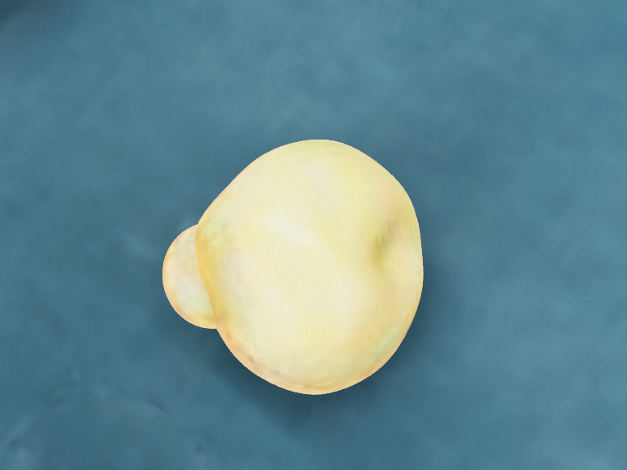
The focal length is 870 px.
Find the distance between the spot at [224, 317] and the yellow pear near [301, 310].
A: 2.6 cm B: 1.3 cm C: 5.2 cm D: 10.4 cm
A

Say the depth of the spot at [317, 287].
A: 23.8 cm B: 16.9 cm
A

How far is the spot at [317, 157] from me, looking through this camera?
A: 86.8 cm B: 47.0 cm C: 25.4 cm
C

